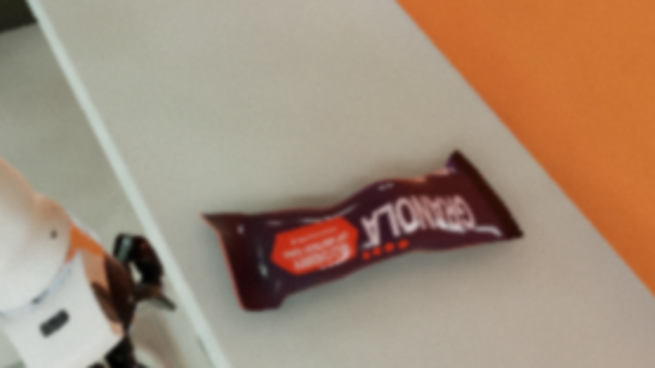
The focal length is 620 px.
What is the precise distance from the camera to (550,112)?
0.336 m

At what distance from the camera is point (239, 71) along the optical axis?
1.079 ft

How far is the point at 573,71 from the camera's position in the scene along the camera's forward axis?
1.037ft

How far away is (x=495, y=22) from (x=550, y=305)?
0.476 feet

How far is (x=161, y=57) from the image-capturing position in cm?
31.8

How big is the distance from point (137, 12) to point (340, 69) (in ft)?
0.386

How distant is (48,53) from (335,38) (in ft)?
2.381

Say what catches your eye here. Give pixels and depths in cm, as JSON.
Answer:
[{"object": "purple snack bar", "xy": [455, 192], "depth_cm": 29.9}]

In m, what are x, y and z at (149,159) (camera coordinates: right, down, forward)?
(-0.086, -0.012, 0.283)

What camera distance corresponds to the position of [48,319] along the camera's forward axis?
1.267 feet

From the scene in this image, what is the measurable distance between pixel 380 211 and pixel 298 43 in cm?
12.6

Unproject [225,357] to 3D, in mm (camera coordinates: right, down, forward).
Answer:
(-43, 70, 245)

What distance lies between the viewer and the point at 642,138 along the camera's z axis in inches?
11.87

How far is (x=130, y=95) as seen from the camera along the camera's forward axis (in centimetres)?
30.0

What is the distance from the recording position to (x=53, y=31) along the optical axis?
309 mm
